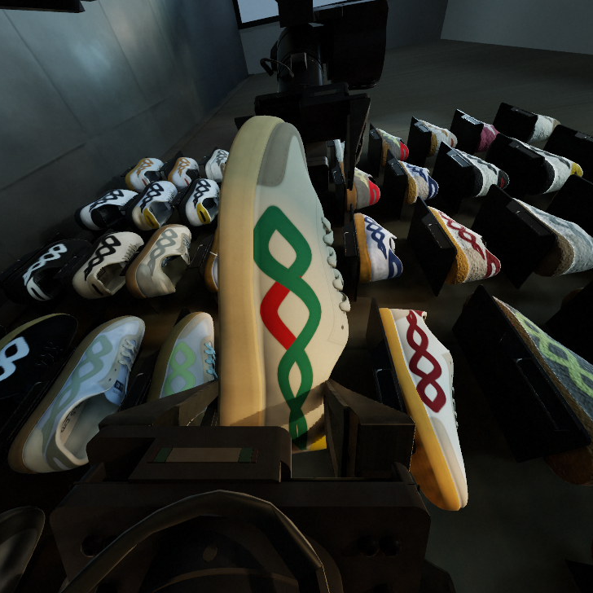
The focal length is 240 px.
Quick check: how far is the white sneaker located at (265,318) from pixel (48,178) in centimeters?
About 120.1 centimeters
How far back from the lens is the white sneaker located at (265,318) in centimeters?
About 14.1 centimeters
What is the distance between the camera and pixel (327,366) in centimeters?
About 15.2 centimeters
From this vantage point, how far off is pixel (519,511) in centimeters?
About 30.2 centimeters
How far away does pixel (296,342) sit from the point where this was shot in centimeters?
About 14.3 centimeters
